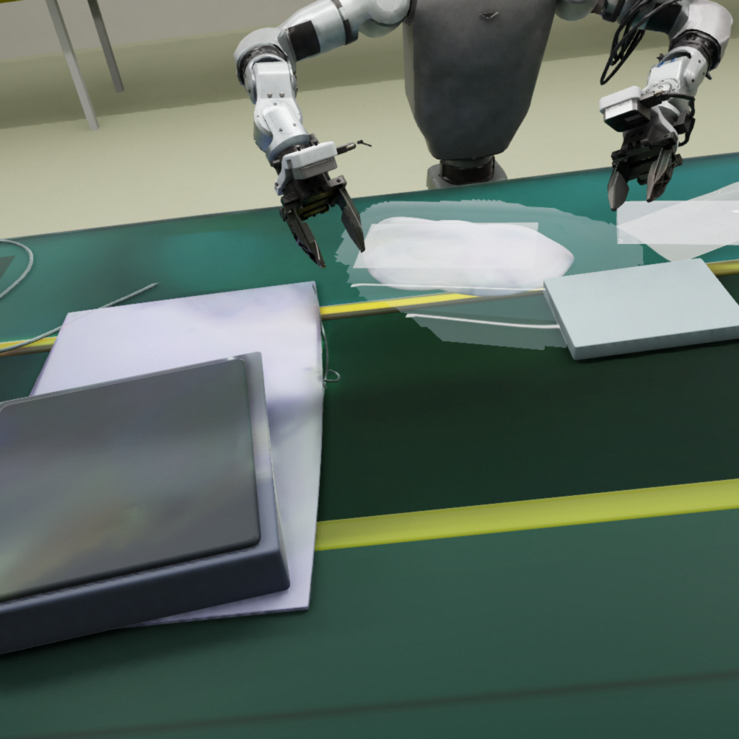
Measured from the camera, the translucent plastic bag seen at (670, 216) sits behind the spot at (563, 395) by twenty-five centimetres.
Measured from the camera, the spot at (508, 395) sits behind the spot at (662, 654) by twenty-five centimetres.
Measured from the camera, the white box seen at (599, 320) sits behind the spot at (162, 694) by twenty-nine centimetres.
